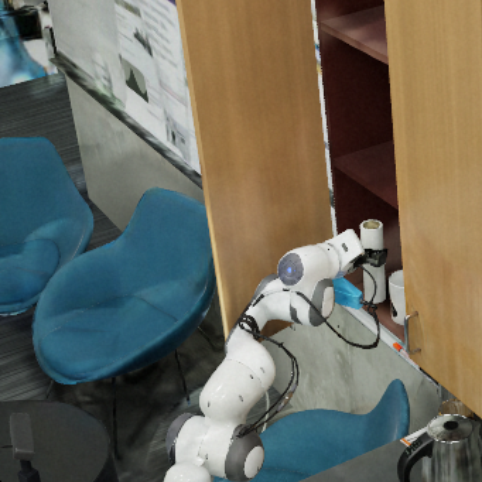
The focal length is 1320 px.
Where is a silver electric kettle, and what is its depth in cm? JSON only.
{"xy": [462, 477], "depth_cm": 321.9}
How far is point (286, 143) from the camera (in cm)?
300.6
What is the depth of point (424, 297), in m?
2.869
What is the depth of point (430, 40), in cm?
252.4
